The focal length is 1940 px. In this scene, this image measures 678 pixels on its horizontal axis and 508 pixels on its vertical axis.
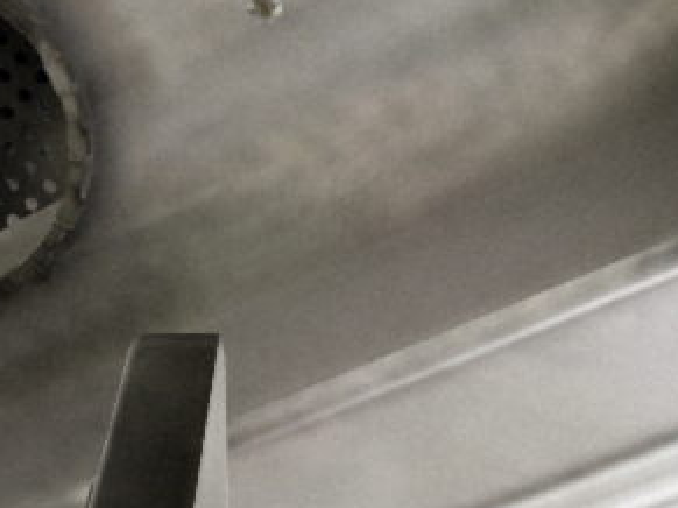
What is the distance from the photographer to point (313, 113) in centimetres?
36.6

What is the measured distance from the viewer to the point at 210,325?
1.094 ft

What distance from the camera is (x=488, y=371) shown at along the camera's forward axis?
0.796 feet

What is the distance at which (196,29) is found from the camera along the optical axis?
1.215ft

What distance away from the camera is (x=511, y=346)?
0.792ft

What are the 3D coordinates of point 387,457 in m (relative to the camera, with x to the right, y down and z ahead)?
(0.006, 0.026, 0.248)

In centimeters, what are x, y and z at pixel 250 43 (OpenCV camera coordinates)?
(-1.7, -4.0, 36.9)

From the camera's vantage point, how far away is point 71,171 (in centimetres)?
37.0

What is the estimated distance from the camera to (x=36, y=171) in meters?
0.381

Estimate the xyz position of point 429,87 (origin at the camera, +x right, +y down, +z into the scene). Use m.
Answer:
(0.017, -0.030, 0.358)

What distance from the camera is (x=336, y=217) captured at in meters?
0.353

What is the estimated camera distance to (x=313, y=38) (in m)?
0.366
